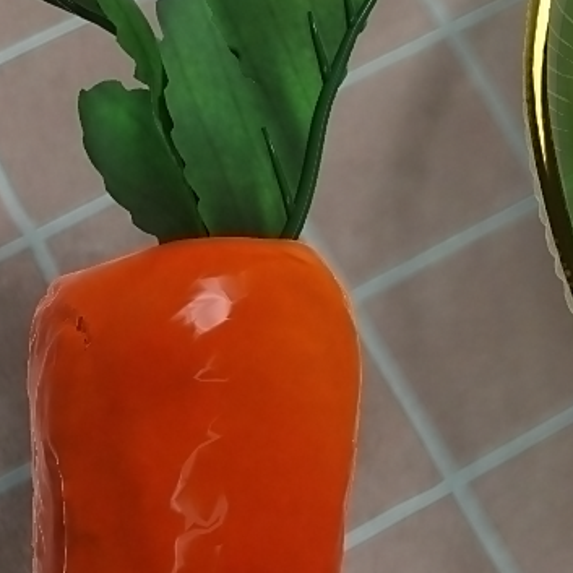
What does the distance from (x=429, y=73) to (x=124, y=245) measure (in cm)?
7.1

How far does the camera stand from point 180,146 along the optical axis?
0.09 metres

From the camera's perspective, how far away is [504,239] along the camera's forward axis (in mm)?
162

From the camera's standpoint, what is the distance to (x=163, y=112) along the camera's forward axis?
90 mm

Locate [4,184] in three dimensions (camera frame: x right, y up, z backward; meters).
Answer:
(-0.056, 0.020, -0.150)

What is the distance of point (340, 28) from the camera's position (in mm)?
95

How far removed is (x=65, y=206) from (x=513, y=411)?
0.10m

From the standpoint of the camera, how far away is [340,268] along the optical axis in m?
0.15

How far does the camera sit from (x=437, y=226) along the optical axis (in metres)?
0.16

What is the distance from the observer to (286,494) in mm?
75

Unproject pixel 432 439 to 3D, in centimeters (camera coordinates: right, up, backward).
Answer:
(2.7, -2.9, -14.9)

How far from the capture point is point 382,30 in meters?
0.17

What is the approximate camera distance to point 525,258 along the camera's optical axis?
0.16m

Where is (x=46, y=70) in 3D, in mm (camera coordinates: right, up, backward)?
(-49, 44, -159)
